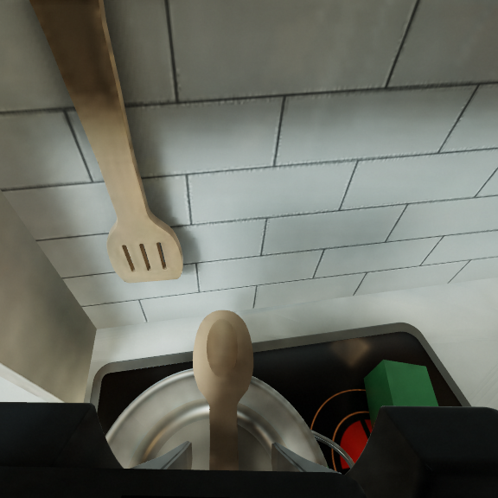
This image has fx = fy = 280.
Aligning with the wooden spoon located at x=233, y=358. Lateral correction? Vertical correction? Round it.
Right 0 inches, up 1 inch.
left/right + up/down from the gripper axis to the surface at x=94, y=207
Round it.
Move 3 inches to the left and 4 inches up.
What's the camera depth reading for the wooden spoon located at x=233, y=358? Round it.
7 inches.
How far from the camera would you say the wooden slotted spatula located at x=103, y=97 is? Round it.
4 inches.
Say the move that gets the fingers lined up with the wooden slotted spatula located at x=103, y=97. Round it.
Left 2 inches, up 6 inches.
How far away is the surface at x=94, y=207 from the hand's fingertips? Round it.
6 inches.
